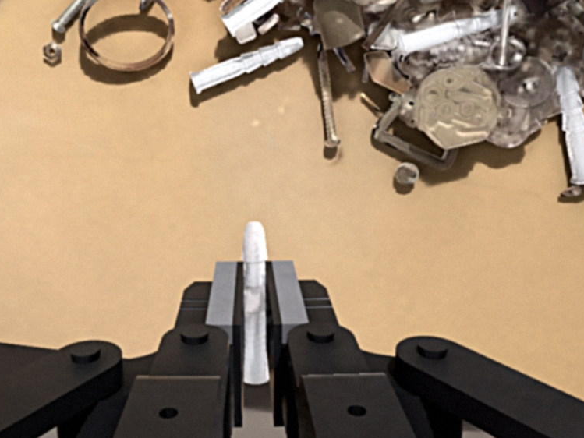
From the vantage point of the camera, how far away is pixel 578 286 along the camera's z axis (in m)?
0.253

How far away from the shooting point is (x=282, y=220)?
0.235 metres

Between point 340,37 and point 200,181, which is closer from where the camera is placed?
point 340,37

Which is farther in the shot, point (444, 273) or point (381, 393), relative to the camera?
point (444, 273)

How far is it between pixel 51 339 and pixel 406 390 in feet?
0.558

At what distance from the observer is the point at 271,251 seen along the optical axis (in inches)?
9.36

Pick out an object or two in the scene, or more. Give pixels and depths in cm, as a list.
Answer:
- white wall plug (430, 38): 20.4 cm

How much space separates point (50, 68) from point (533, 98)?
0.158 m

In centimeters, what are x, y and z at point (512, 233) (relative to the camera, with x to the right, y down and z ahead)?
(8.0, 0.5, 24.5)

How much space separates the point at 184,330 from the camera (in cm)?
11.4

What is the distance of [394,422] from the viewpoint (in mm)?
84

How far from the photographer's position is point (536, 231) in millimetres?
245

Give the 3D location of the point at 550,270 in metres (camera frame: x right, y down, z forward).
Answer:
(0.095, 0.019, 0.250)

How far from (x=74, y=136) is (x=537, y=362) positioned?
7.63 inches

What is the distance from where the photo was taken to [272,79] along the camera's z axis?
22.0 centimetres

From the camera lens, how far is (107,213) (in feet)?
0.743

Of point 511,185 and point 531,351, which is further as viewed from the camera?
point 531,351

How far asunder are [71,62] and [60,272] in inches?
2.98
